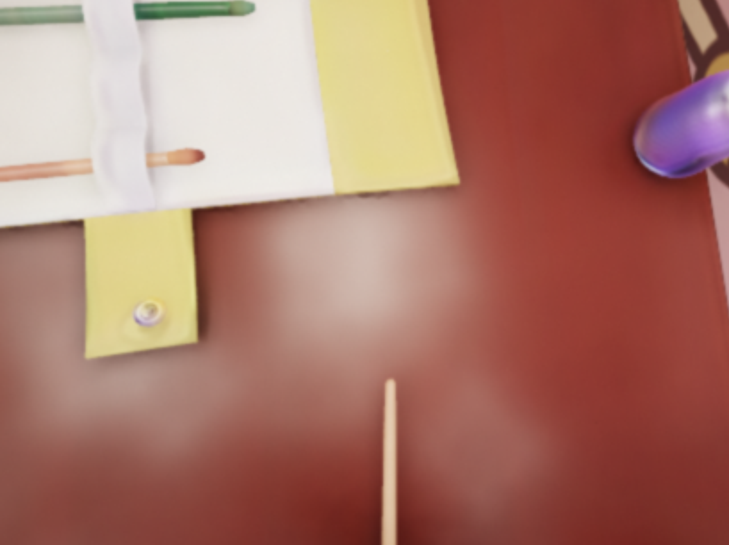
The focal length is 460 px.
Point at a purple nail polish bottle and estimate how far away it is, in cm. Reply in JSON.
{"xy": [662, 138], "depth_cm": 16.7}
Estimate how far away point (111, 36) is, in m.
0.15
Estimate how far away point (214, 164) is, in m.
0.15
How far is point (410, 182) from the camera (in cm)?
16.2
